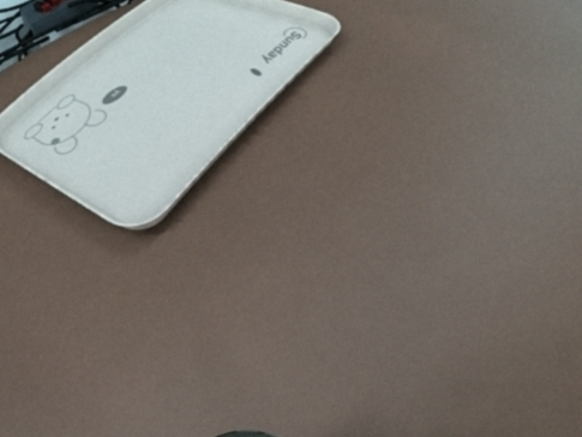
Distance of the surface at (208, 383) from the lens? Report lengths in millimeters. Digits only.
268
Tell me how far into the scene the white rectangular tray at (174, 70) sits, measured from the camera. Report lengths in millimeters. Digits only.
429
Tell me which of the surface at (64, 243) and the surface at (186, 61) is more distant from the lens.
surface at (186, 61)
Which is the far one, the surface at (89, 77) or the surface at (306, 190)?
surface at (89, 77)
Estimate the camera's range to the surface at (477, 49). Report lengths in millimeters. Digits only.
465
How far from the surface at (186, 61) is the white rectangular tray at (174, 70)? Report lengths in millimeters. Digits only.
16
